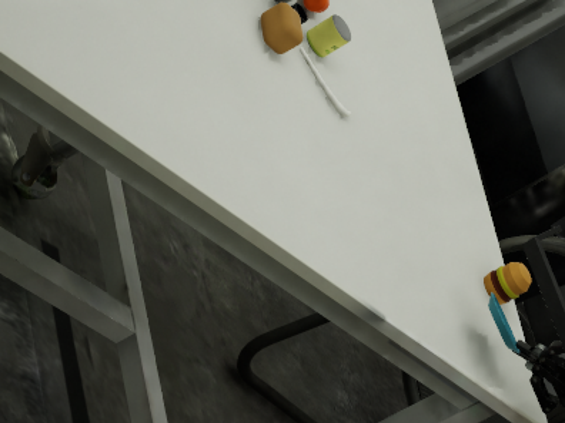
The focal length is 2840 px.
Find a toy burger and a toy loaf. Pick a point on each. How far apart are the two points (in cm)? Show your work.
Toy burger: pixel (504, 282), depth ≈ 421.6 cm
Toy loaf: pixel (277, 36), depth ≈ 388.4 cm
Offset across the image ≈ 44.4 cm
Depth offset = 421.6 - 388.4 = 33.2 cm
Distance = √(offset across the image² + depth offset²) = √(44.4² + 33.2²) = 55.4 cm
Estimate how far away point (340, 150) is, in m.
3.968
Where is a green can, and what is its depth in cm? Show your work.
Pixel: (334, 30)
Edge pixels: (311, 47), (346, 25)
Span in pixels = √((346 - 311)² + (47 - 25)²) = 41 px
Actual span ≈ 6.1 cm
Depth = focal length · actual span / span in pixels = 2840 · 6.1 / 41 = 422.5 cm
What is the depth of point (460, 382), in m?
4.013
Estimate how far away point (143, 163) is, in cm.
342.4
